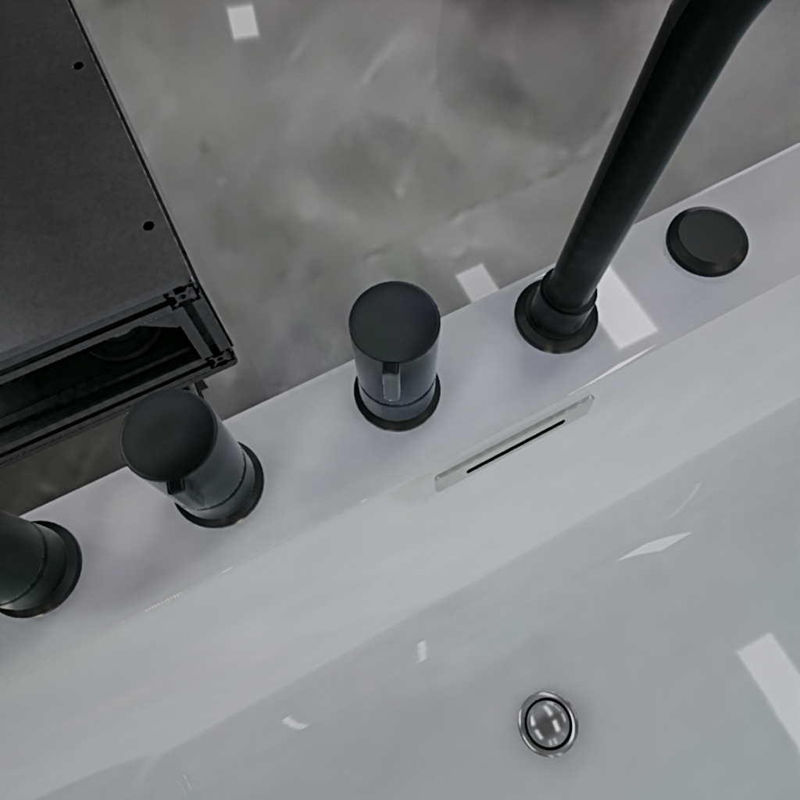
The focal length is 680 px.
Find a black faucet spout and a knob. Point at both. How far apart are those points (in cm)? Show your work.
Black faucet spout: at (651, 107), depth ≈ 22.1 cm
Knob: at (409, 342), depth ≈ 28.4 cm
Difference across the image ≈ 10.5 cm
Depth difference = 28.4 - 22.1 = 6.3 cm
Distance = sqrt(difference across the image^2 + depth difference^2) = sqrt(10.5^2 + 6.3^2) = 12.2 cm
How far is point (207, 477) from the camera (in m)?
0.28
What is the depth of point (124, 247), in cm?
56.2
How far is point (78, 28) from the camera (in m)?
0.65
